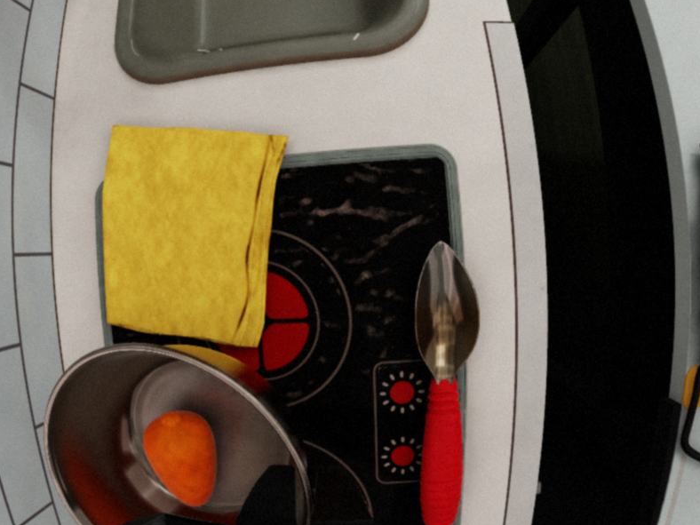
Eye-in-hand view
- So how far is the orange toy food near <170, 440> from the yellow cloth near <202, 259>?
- The distance of the orange toy food near <170, 440> from the yellow cloth near <202, 259> is about 0.091 meters.
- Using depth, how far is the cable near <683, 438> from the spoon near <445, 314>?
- The direct distance between the cable near <683, 438> and the spoon near <445, 314> works out to 0.188 meters.
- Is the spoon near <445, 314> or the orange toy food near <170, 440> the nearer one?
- For the spoon near <445, 314> versus the orange toy food near <170, 440>, closer to the camera is the orange toy food.
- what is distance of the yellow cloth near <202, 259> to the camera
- The estimated depth of the yellow cloth near <202, 259> from the camera is 0.214 meters.
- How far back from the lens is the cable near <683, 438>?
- The cable near <683, 438> has a depth from the camera of 0.212 meters.
